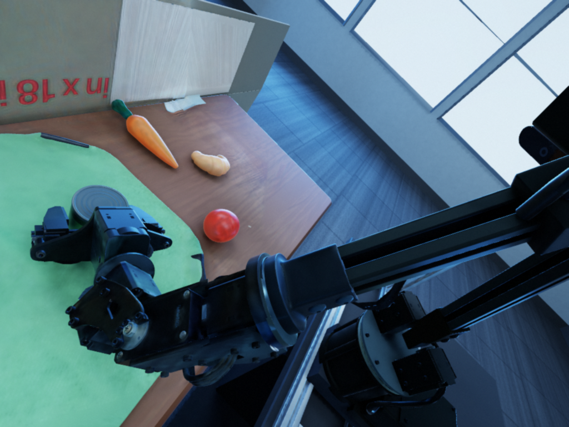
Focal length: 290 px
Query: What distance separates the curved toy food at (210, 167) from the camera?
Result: Around 453 mm.
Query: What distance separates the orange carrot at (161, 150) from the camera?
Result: Around 412 mm.
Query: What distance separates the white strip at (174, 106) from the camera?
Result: Around 516 mm.
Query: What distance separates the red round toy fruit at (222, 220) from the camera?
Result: Around 366 mm.
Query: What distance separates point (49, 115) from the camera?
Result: Around 358 mm.
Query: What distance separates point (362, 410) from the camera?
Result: Around 350 mm.
